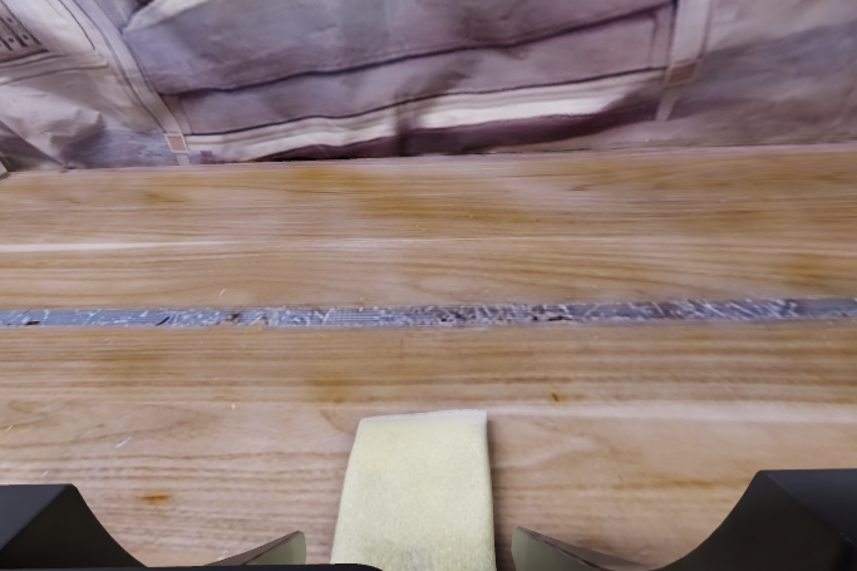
How far must I push the gripper forward so the fingertips line up with point column 735, row 266? [cm] Round it. Digits only.
21
From fingertips to point column 60, row 301, what's the distance? [cm] Round it. Digits only.
37
Estimate the straight-line distance from the gripper tips to point column 260, row 208. [cm] Round it. Digits only.
38
Gripper needs to go left or right to reach point column 735, row 266?
right
Identify whether the end effector should move up or down in the wrist image to point at point column 735, row 266.
up
